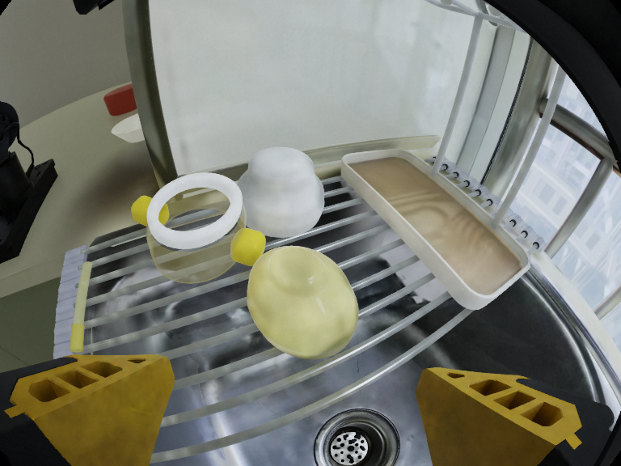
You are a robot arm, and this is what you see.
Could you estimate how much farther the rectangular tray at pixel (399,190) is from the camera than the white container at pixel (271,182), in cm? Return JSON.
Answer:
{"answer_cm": 6.5}
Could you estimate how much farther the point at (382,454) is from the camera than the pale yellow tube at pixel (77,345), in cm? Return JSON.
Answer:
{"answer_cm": 12.8}
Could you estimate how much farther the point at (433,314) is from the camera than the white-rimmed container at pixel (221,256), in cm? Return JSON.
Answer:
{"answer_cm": 13.6}
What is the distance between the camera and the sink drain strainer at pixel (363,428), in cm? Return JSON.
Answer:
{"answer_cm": 28.2}
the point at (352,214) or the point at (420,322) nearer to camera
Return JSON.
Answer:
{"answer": "point at (352,214)"}
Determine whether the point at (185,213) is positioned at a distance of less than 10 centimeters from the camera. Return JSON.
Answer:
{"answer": false}
